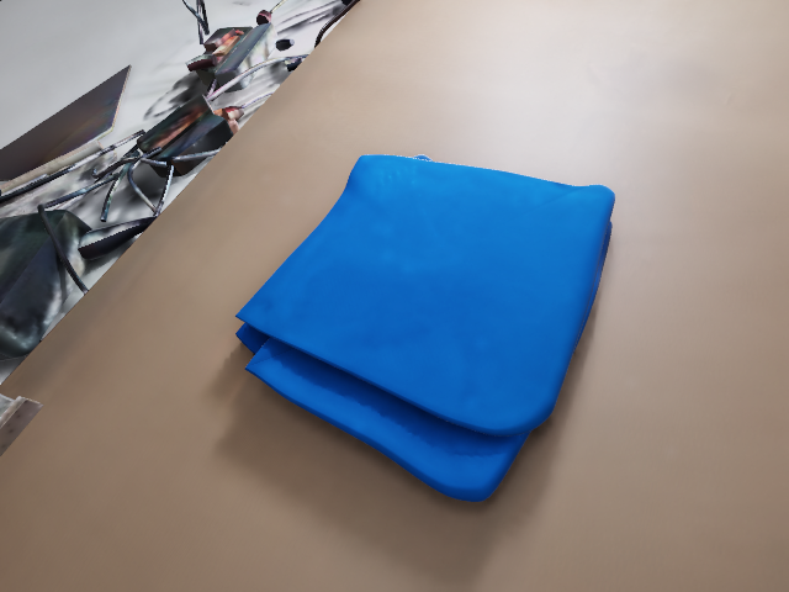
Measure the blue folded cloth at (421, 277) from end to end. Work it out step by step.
Actual span ≈ 18.2 cm
Endpoints: (324, 218), (568, 367)
Span in pixels = √((568 - 324)² + (367 - 218)²) = 286 px
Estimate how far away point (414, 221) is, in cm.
27.5
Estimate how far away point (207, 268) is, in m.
0.32
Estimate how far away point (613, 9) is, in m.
0.40
